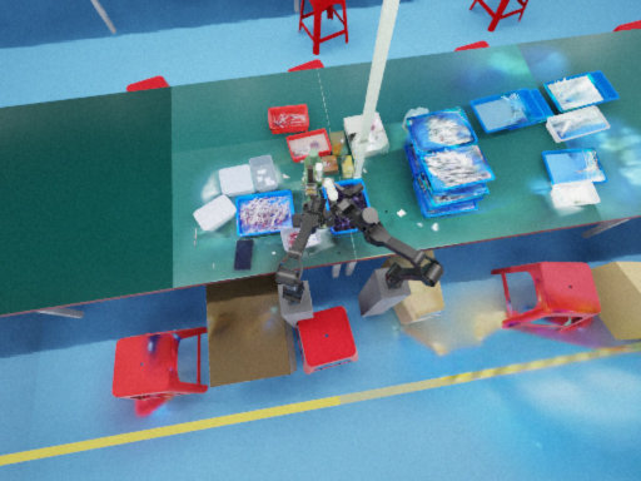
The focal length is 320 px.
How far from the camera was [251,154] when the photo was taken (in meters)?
1.72

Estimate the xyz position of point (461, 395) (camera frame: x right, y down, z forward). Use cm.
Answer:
(88.9, 97.6, 203.0)

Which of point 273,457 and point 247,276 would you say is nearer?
point 247,276

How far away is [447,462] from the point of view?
1.91m

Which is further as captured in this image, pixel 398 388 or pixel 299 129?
pixel 398 388

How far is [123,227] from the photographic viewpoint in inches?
62.16

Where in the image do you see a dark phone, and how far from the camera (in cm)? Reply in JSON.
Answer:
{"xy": [239, 264], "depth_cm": 150.3}

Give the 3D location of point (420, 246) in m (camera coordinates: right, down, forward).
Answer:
(0.479, 0.027, 1.546)

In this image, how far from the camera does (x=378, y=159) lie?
1705mm

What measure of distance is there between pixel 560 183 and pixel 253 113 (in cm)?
166.1

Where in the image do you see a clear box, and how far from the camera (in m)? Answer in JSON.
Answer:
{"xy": [261, 160], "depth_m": 1.664}

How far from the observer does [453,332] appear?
215.5 centimetres

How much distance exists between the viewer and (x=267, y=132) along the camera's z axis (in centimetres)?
176.3

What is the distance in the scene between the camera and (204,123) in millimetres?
1783

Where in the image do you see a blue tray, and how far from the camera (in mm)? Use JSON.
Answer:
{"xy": [248, 197], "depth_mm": 1593}

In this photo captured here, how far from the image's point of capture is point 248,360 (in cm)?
165.7

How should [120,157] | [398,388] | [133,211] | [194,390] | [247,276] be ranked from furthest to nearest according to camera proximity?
1. [398,388]
2. [194,390]
3. [120,157]
4. [133,211]
5. [247,276]

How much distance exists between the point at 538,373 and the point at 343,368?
4.125 feet

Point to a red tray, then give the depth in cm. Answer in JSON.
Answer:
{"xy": [281, 110], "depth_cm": 176.8}

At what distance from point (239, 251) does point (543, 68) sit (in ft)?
6.75

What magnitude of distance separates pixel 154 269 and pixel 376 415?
1.55 m
